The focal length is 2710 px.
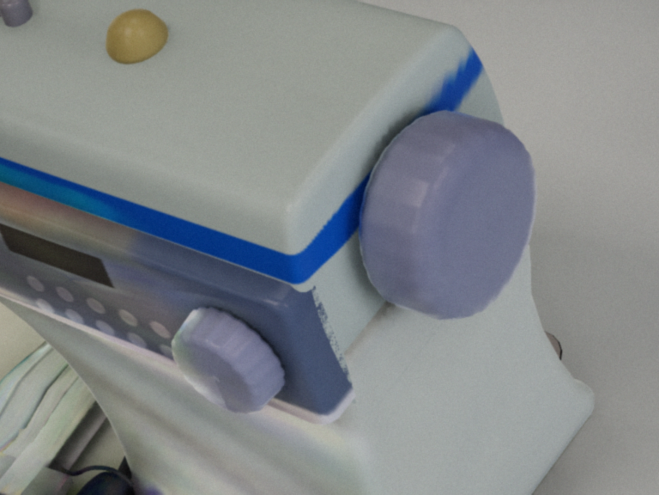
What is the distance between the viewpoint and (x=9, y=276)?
1035 mm

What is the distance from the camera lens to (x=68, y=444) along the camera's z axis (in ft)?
3.842

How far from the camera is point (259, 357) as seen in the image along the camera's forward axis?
94.2 cm

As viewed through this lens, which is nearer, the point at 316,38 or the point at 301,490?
the point at 316,38

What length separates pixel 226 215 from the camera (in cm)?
93.4

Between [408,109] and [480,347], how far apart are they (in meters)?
0.128

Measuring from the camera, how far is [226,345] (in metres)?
0.939

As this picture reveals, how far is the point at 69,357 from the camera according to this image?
1.086m

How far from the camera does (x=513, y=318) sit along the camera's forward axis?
1057 mm

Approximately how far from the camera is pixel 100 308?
3.307 feet

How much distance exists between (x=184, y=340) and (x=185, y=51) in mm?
110

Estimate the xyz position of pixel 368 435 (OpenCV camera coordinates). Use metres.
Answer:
(0.014, 0.068, 0.988)

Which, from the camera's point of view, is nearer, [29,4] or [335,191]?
[335,191]

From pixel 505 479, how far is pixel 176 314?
0.572 feet

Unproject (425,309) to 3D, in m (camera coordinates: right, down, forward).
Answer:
(0.033, 0.022, 0.940)

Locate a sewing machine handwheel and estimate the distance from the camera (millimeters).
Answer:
(482, 190), 936 millimeters

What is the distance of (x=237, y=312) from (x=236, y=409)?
39mm
